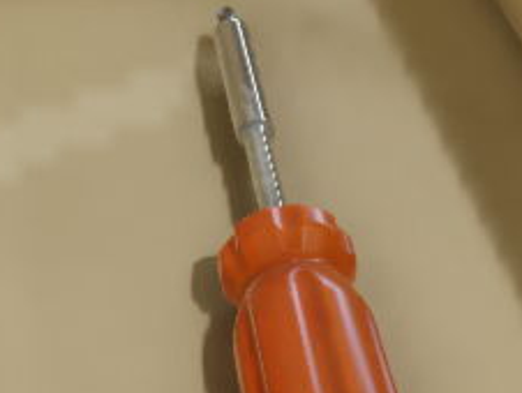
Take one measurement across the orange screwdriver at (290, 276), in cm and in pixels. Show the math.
Real span ≈ 3.0 cm
Opposite edges: (221, 290), (357, 263)
Span in the image = √((357 - 221)² + (290 - 263)²) = 139 px
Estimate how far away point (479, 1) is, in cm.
46.5
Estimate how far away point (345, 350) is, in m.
0.308
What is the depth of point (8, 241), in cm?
38.4
